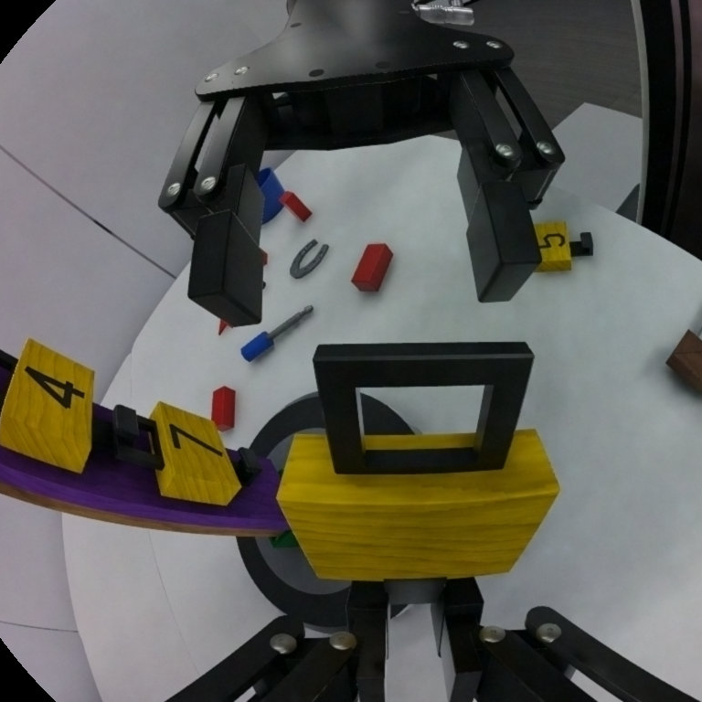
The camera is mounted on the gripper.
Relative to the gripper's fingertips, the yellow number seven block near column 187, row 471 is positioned 2.7 in left, 0.7 in up and 0.8 in forward.
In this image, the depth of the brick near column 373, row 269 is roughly 10.4 in.
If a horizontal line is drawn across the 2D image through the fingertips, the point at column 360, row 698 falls below it.
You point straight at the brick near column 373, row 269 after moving 0.8 in left and 4.6 in up.
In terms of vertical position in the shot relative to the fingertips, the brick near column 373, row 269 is further up.
